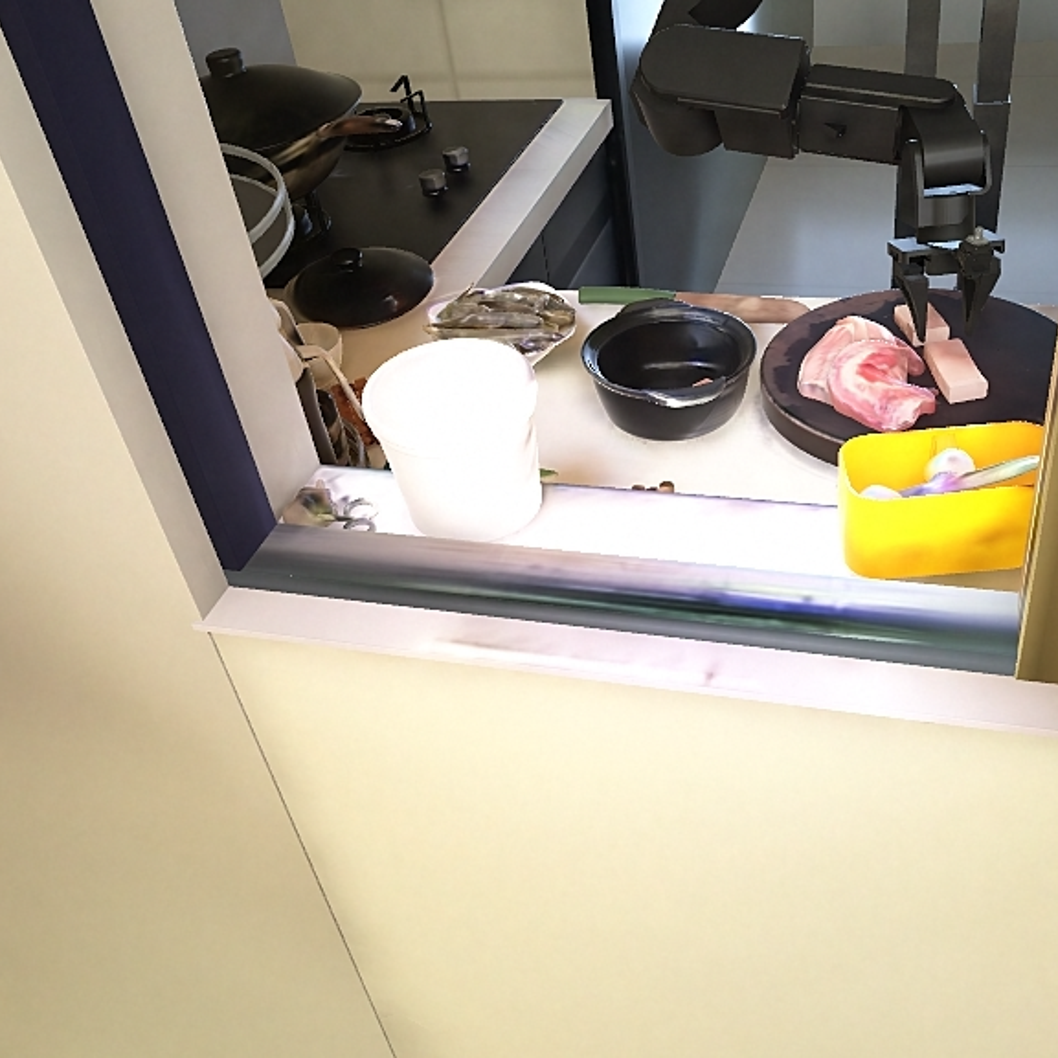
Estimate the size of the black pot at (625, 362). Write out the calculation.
Real size ≈ 17.9 cm
Edges: (580, 349), (745, 390)
Apparent size = √((745 - 580)² + (390 - 349)²) = 170 px
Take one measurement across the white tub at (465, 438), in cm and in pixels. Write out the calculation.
Real size ≈ 11.3 cm
Edges: (380, 443), (536, 437)
Apparent size = √((536 - 380)² + (443 - 437)²) = 156 px
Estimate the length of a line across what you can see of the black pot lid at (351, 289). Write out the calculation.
Real size ≈ 20.1 cm
Edges: (284, 289), (431, 289)
Apparent size = 431 - 284 = 147 px
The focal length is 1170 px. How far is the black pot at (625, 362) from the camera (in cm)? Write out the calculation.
Distance = focal length × real size / apparent size = 1170 × 17.9 / 170 = 123.2 cm
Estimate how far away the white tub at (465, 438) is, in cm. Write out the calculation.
Distance = focal length × real size / apparent size = 1170 × 11.3 / 156 = 84.8 cm
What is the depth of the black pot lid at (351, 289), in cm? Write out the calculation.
Distance = focal length × real size / apparent size = 1170 × 20.1 / 147 = 160.0 cm
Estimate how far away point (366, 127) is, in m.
1.458
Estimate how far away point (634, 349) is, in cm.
130.0
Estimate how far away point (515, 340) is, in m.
1.320
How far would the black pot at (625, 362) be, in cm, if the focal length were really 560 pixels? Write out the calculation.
Distance = focal length × real size / apparent size = 560 × 17.9 / 170 = 59.0 cm
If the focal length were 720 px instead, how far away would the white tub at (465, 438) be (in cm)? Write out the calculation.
Distance = focal length × real size / apparent size = 720 × 11.3 / 156 = 52.2 cm
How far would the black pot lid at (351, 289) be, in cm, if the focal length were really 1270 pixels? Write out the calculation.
Distance = focal length × real size / apparent size = 1270 × 20.1 / 147 = 173.7 cm
